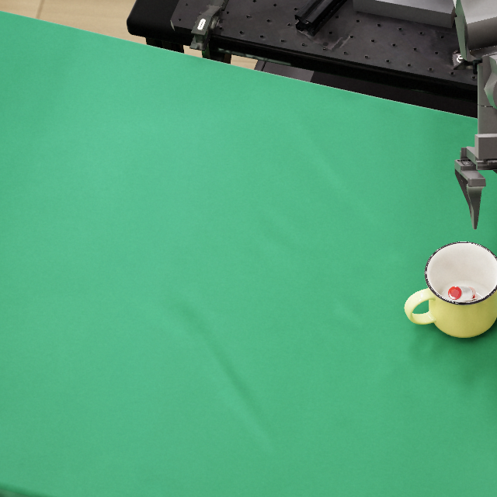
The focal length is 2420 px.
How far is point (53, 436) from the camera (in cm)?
295.0
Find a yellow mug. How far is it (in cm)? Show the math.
Position in the image: (481, 273)
Edges: (443, 332), (474, 243)
Apparent size = √((474 - 443)² + (332 - 243)²) = 94 px
Real size ≈ 11.8 cm
Depth = focal length × real size / apparent size = 2420 × 11.8 / 94 = 303.8 cm
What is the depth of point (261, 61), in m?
4.048
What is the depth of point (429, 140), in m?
3.205
